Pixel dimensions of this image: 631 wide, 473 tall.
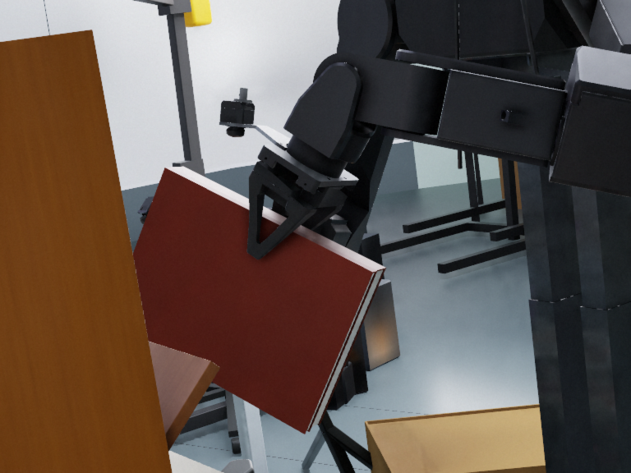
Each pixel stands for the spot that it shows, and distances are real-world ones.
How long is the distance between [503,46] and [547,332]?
1.411ft

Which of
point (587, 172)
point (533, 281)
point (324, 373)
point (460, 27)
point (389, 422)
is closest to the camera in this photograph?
point (587, 172)

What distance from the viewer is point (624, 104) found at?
1.008 meters

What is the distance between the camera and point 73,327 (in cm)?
76.7

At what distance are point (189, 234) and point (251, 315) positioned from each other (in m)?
0.099

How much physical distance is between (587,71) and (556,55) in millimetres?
470

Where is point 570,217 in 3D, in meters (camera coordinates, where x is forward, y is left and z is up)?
(1.670, -0.349, 0.026)

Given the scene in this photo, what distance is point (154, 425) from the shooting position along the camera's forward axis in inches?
31.43

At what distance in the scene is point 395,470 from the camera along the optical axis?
2.724 meters

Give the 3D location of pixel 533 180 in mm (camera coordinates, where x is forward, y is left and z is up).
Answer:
(1641, -294, 76)

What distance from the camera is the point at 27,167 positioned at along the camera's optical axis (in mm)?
746

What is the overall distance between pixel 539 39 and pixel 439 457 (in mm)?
1539

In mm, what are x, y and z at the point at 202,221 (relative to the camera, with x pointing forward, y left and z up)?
(1157, 107, 14)

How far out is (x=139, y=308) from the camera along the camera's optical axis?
788 mm

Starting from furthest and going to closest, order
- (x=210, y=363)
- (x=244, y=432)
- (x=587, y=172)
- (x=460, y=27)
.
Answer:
(x=244, y=432)
(x=460, y=27)
(x=587, y=172)
(x=210, y=363)

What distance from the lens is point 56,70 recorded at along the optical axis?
75.1cm

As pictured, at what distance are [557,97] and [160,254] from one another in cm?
40.5

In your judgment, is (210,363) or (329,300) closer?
(210,363)

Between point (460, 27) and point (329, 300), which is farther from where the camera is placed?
point (460, 27)

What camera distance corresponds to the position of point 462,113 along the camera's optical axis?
1.057 m

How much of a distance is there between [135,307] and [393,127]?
1.196 ft

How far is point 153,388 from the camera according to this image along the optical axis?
0.796m

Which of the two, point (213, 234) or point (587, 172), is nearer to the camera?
point (587, 172)
